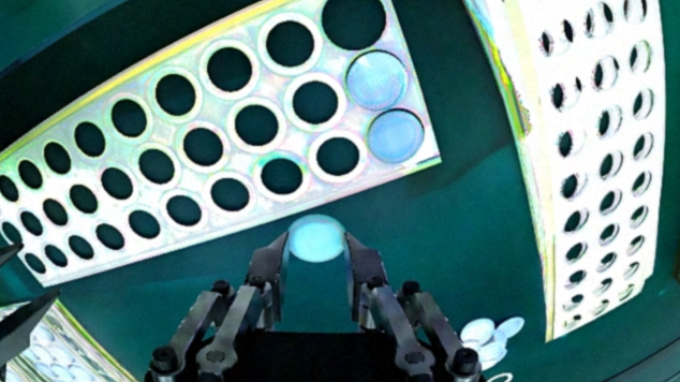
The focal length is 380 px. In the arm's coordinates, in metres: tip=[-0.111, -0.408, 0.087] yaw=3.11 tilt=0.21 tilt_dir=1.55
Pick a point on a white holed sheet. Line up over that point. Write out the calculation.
White holed sheet: at (230, 30)
Where the gripper would land: (316, 201)
Offset right in the picture ≈ -0.044 m
Offset up in the picture ≈ 0.103 m
Picture right, in the arm's axes = (cos(yaw), sin(yaw)) = (cos(3.11), sin(3.11)) = (-1.000, 0.032)
Picture up, in the arm's axes = (-sin(yaw), cos(yaw)) = (-0.032, -1.000)
Move = offset right × picture right + offset up × picture up = -0.044 × (-1.000, 0.032) + 0.103 × (-0.032, -1.000) = (0.041, -0.104) m
Target = tip + move = (-0.111, -0.408) + (0.041, -0.104) = (-0.070, -0.512) m
Distance to move = √(0.041² + (-0.104)²) = 0.112 m
Lined up already (within 0.02 m)? 0.112 ≥ 0.02, so no
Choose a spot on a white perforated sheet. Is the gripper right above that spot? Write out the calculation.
White perforated sheet: at (527, 16)
Where the gripper would land: (316, 201)
Offset right in the picture ≈ 0.113 m
Offset up in the picture ≈ 0.117 m
Picture right, in the arm's axes = (cos(yaw), sin(yaw)) = (cos(3.11), sin(3.11)) = (-1.000, 0.032)
Picture up, in the arm's axes = (-sin(yaw), cos(yaw)) = (-0.032, -1.000)
Move = offset right × picture right + offset up × picture up = 0.113 × (-1.000, 0.032) + 0.117 × (-0.032, -1.000) = (-0.117, -0.113) m
Target = tip + move = (-0.111, -0.408) + (-0.117, -0.113) = (-0.228, -0.521) m
Distance to move = √((-0.117)² + (-0.113)²) = 0.163 m
Lined up (within 0.02 m)? 0.163 ≥ 0.02, so no
